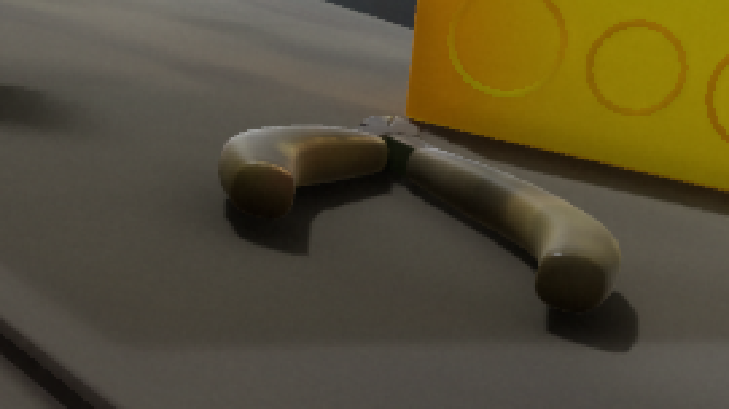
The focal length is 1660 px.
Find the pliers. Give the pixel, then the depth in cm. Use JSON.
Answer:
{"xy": [593, 251], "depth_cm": 22.9}

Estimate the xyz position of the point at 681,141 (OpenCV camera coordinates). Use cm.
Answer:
(6.9, -1.4, 37.3)

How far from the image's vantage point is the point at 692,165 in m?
0.374

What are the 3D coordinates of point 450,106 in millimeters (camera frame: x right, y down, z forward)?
(19, -22, 379)

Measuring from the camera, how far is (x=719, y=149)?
0.372 m

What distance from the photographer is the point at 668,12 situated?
365mm

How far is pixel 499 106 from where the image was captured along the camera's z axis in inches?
14.85

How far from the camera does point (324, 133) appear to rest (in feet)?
0.921

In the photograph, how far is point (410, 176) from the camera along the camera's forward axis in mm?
299

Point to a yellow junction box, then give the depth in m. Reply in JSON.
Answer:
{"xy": [509, 65], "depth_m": 0.374}

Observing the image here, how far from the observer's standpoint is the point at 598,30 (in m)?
0.369

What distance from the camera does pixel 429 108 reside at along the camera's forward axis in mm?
380
